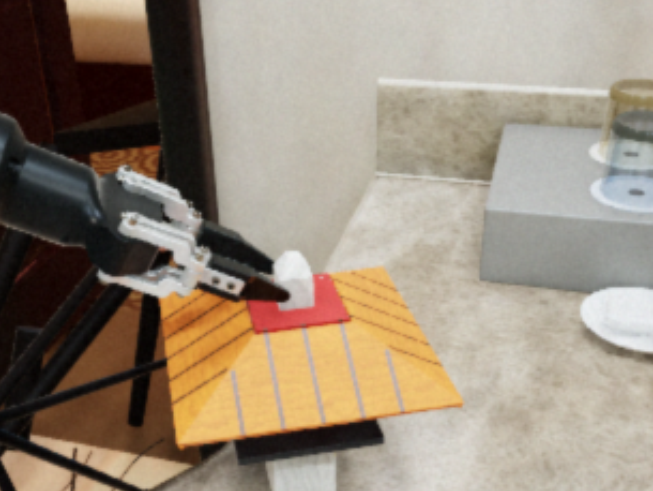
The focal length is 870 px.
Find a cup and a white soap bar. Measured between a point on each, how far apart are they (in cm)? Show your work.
Cup: pixel (632, 136), depth ≈ 82.4 cm
White soap bar: pixel (626, 320), depth ≈ 80.1 cm
Gap in the image plane ≈ 17.4 cm
Depth gap = 82.4 - 80.1 = 2.3 cm
Total distance = √(gap in the image plane² + depth gap²) = √(17.4² + 2.3²) = 17.6 cm
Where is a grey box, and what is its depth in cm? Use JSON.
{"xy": [547, 234], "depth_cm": 86.3}
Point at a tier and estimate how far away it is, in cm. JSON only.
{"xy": [335, 331], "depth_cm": 54.3}
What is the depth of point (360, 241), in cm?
100.3
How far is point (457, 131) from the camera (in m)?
1.10
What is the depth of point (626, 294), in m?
0.86
